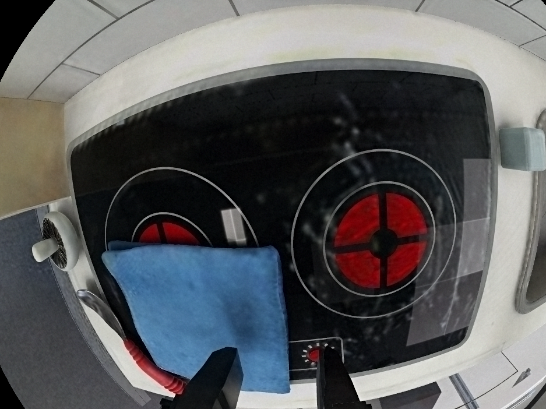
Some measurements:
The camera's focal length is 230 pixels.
Operator: Report the horizontal and vertical correction that brings the gripper in line with the metal utensil.
Robot: Approximately 8.6 cm left and 5.6 cm down.
Operator: Is the blue cloth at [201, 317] less than 3 cm from where the fingers end?
Robot: No
Operator: To get the tool pointing straight at the spot at [176, 110], which way do I go and by how much?
Robot: The move is 4.9 cm left and 12.7 cm up.
Operator: The spot at [460, 43] sideways from the fingers: how far?
Robot: 10.7 cm right, more or less.
Operator: The spot at [150, 62], left or right of the fingertips, and how much?
Robot: Something like 7.2 cm left.
Operator: What's the forward offset of the metal utensil from the fingertips along the tool axis?
Robot: 0.9 cm in the pointing direction.
